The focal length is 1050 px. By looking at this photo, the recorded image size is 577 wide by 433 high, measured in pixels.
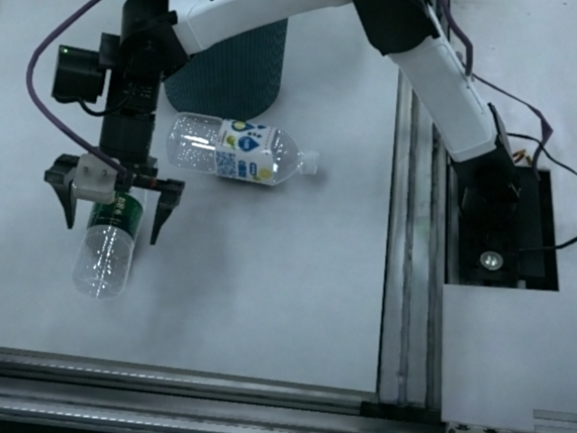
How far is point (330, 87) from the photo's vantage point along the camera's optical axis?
59.30 inches

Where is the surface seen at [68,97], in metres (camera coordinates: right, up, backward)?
(-0.228, 0.123, -1.076)

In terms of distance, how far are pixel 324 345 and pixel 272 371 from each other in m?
0.070

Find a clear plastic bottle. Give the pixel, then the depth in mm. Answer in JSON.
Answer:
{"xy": [262, 149], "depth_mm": 1336}

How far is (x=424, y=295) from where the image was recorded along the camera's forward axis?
4.222 ft

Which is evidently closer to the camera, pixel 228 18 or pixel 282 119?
pixel 228 18

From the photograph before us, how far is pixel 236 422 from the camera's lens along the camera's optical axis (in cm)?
121.2

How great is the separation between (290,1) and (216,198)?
39.1 centimetres

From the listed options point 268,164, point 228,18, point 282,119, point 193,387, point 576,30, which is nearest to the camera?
point 228,18

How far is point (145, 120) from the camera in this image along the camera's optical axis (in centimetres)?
112.2

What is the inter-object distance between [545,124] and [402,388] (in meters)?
0.405

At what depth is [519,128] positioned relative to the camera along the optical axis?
1.453 metres

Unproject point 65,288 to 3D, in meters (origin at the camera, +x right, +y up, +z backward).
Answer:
(-0.271, -0.087, -1.268)

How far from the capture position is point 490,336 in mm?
1234

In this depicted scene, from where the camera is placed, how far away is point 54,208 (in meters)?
1.351

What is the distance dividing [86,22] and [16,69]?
0.460ft

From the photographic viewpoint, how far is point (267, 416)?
3.967ft

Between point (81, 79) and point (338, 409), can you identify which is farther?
point (338, 409)
